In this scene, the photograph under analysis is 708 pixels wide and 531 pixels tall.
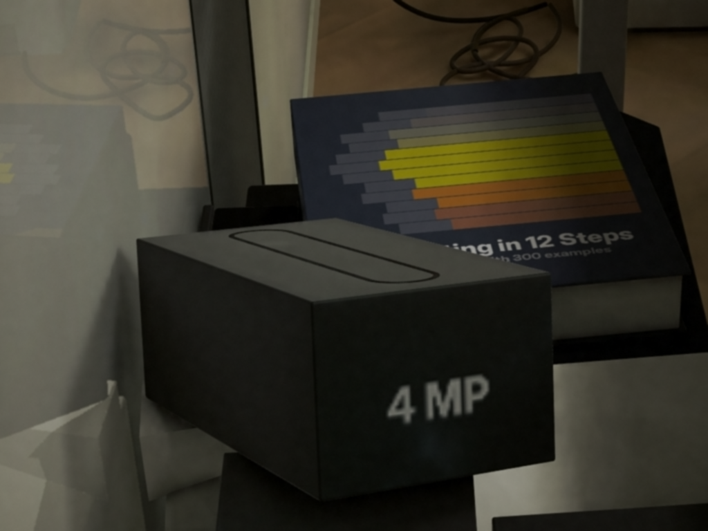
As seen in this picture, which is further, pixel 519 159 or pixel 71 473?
pixel 519 159

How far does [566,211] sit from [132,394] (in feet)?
0.996

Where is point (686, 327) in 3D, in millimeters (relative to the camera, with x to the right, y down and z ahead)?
(185, 34, 1017)

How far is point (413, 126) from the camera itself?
3.722ft

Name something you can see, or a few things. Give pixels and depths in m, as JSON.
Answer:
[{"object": "black box", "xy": [294, 326], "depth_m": 0.674}]

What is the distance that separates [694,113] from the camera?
2.202m

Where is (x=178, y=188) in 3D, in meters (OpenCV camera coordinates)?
(-0.100, -0.044, 1.046)

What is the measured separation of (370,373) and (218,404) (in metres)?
0.107

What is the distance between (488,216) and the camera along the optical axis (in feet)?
3.426

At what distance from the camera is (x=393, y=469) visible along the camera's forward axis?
0.681 metres

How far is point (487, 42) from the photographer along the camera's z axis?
236.6 centimetres

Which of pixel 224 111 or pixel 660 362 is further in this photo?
pixel 224 111

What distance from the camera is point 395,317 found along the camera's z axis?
2.208 ft

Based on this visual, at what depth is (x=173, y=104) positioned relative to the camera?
1034mm

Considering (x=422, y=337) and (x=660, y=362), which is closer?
(x=422, y=337)

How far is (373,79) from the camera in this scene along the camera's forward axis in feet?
7.593

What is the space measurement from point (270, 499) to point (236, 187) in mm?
645

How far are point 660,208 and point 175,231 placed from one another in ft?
0.905
